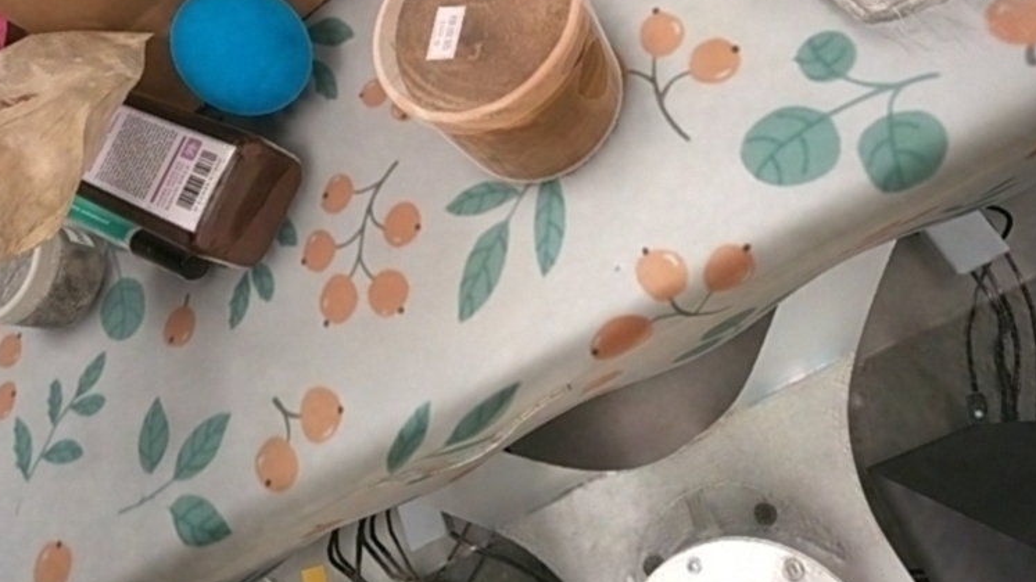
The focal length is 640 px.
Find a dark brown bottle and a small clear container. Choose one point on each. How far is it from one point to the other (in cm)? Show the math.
Dark brown bottle: pixel (183, 157), depth ≈ 29.2 cm
Small clear container: pixel (76, 255), depth ≈ 33.9 cm
Difference across the image ≈ 9.6 cm
Depth difference = 33.9 - 29.2 = 4.7 cm
Straight-line distance = sqrt(difference across the image^2 + depth difference^2) = sqrt(9.6^2 + 4.7^2) = 10.7 cm
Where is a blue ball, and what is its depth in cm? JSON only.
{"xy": [215, 43], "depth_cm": 28.2}
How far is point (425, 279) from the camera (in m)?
0.280
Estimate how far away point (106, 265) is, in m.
0.353
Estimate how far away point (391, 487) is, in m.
0.305
